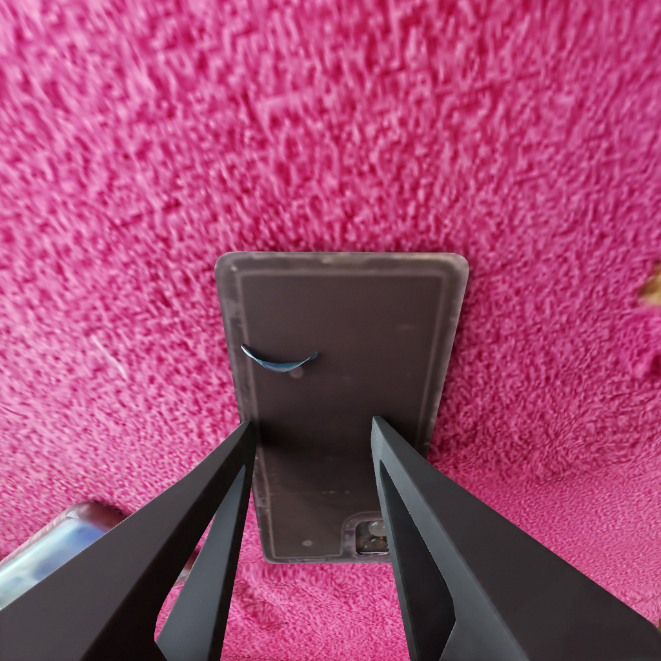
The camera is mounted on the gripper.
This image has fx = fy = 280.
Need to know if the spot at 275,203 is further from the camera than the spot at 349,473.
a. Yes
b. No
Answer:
b.
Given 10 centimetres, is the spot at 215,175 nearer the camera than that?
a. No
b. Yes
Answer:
b.
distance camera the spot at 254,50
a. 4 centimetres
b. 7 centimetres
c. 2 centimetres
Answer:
b.
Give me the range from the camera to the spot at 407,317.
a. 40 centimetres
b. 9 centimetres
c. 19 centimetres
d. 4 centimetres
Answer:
b.
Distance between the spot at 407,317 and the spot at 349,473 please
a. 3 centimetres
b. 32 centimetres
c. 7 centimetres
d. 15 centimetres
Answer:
c.
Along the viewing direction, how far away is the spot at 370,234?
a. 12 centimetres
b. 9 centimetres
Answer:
b.
